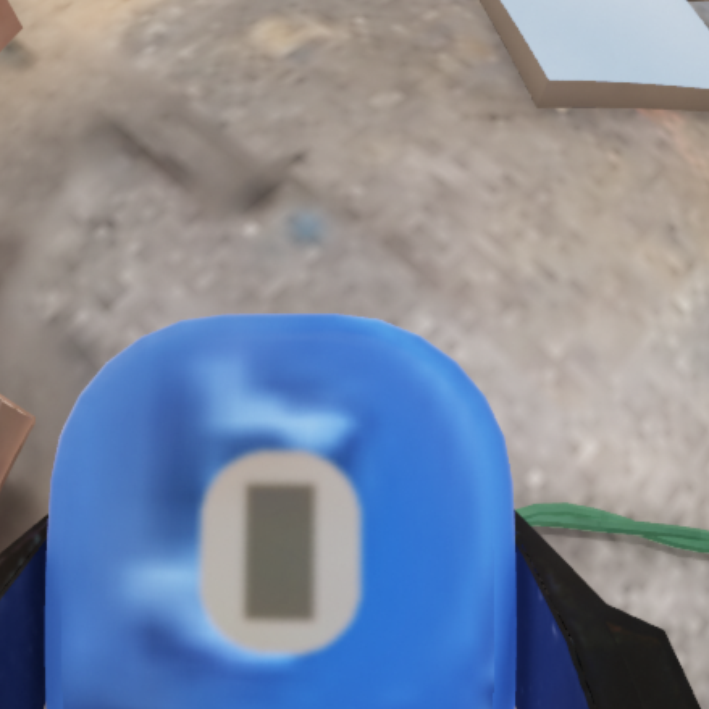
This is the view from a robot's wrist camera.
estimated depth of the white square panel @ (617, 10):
10 inches
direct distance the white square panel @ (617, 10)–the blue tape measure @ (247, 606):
12 inches
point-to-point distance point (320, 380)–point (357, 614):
1 inch
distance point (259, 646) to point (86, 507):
1 inch
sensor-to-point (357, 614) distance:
3 inches
